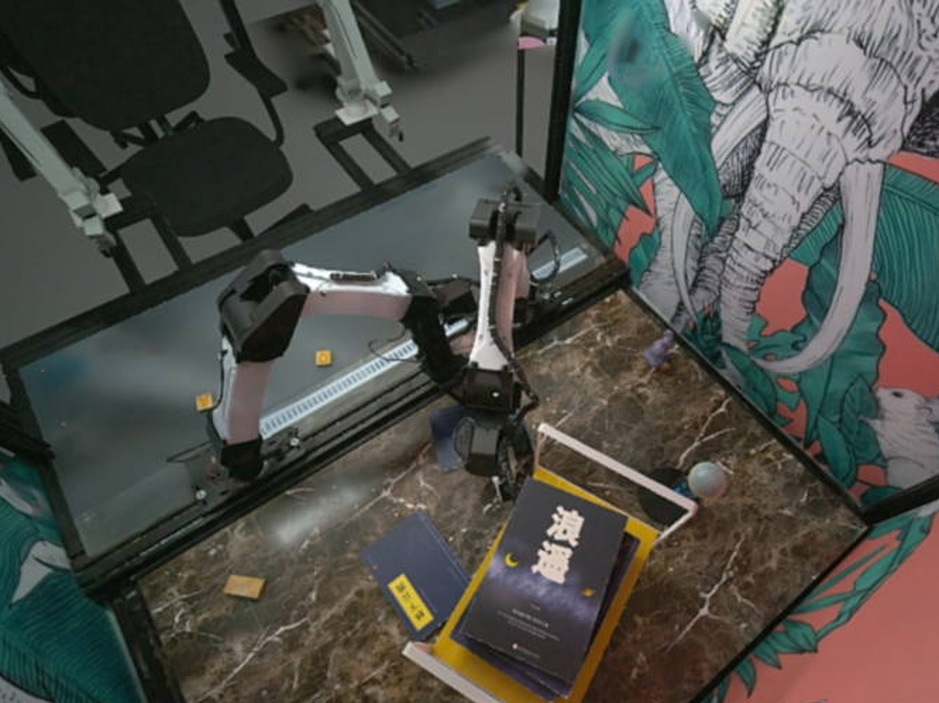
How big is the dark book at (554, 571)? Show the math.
True size ≈ 20.9 cm
Edge pixels: (517, 657), (586, 499)
Size in pixels = √((586 − 517)² + (657 − 499)²) = 172 px
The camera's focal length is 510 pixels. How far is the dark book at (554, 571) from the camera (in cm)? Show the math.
Depth = focal length × true size ÷ size in pixels = 510 × 20.9 ÷ 172 = 62.0 cm
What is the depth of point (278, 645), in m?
0.832
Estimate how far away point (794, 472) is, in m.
1.003
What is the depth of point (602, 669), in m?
0.831
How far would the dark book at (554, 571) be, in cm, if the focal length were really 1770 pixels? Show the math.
Depth = focal length × true size ÷ size in pixels = 1770 × 20.9 ÷ 172 = 215.1 cm
